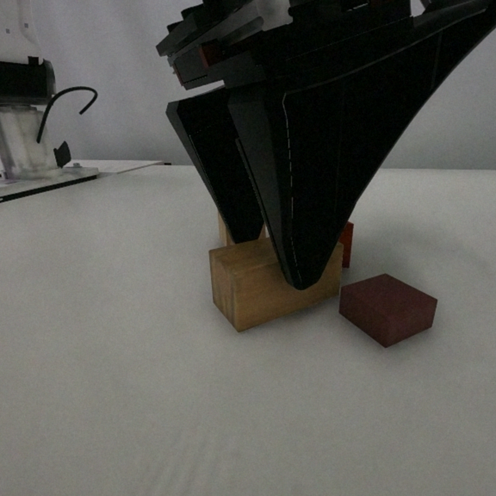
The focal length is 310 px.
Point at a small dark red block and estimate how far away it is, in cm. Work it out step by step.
Location: (382, 313)
Endpoints: (341, 288), (425, 330)
Size in the image = sqrt((425 - 341)^2 + (330 - 288)^2) = 94 px
Physical size ≈ 3.9 cm
Depth = focal length * physical size / size in the image = 310 * 3.9 / 94 = 12.9 cm
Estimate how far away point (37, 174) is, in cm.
42.6
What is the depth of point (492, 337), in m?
0.131
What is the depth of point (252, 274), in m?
0.127
